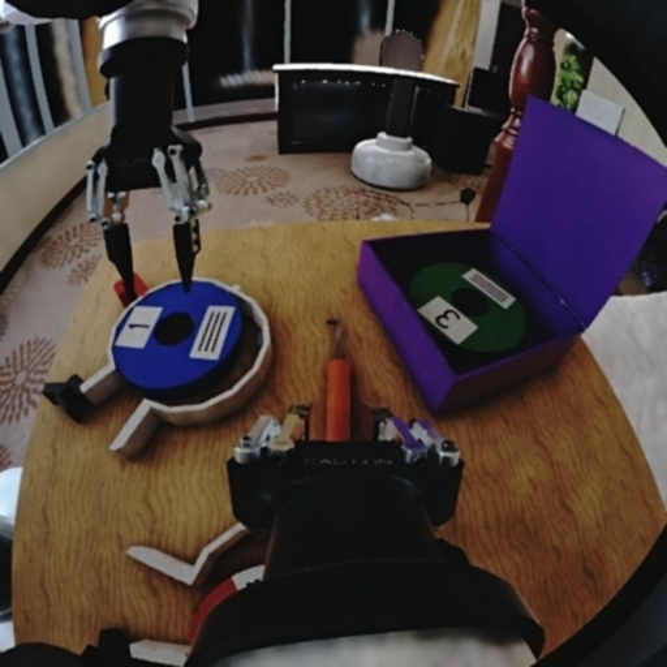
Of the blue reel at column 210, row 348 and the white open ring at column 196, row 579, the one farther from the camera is the blue reel.
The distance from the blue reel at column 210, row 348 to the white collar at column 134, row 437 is 9.6cm.
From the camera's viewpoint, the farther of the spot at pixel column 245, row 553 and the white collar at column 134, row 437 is the white collar at column 134, row 437.
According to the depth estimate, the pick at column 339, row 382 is 25.0cm from the camera.
